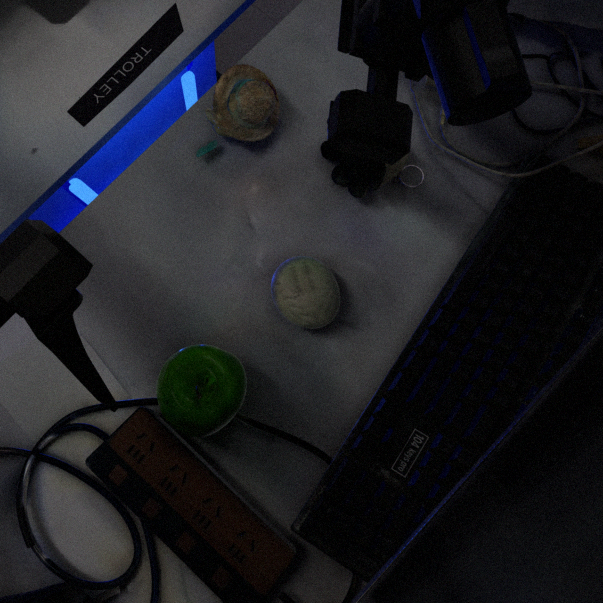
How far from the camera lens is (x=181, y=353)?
2.094 ft

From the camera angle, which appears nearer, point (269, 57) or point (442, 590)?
point (442, 590)

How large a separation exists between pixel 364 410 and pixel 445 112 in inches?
11.28

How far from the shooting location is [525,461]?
16.98 inches

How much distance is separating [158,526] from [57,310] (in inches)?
13.04

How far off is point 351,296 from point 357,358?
62 mm

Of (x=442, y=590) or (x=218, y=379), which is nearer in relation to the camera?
(x=442, y=590)

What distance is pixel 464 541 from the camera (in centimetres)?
40.4

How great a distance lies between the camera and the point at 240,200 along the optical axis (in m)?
0.743

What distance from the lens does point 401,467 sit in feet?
2.099

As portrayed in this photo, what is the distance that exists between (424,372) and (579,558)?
1.322ft

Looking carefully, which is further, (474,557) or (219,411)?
(219,411)

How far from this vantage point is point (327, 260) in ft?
2.380

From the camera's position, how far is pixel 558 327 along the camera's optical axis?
673mm

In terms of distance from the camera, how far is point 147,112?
1099 mm

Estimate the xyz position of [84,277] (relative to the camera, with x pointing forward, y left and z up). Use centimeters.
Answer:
(35.0, 10.3, 1.2)

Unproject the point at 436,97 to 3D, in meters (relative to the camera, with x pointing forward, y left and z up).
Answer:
(0.770, -0.141, 0.214)
